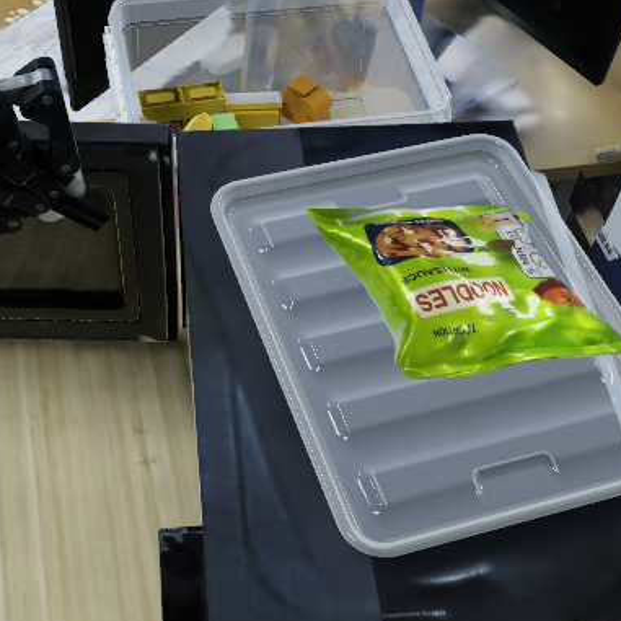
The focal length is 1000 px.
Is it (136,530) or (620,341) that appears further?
(136,530)

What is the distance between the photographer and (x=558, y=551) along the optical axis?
1.902 feet

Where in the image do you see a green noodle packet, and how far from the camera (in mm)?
(436, 303), 602 mm

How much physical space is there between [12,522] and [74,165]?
16.22 inches

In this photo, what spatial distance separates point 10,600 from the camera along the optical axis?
30.97 inches

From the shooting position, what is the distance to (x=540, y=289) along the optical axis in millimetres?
635

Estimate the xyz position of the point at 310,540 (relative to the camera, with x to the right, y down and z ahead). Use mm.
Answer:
(0, 133, 570)

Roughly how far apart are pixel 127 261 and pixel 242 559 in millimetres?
380

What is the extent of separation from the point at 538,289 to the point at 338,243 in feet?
0.416

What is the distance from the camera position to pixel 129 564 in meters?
0.817

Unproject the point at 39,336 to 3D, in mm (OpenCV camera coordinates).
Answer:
(-259, 25, 939)

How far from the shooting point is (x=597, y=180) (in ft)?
5.252

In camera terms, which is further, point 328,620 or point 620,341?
point 620,341

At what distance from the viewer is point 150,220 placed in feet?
2.724

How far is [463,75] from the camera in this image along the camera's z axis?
1535mm

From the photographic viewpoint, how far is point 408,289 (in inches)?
24.05

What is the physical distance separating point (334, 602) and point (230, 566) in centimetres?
6.2
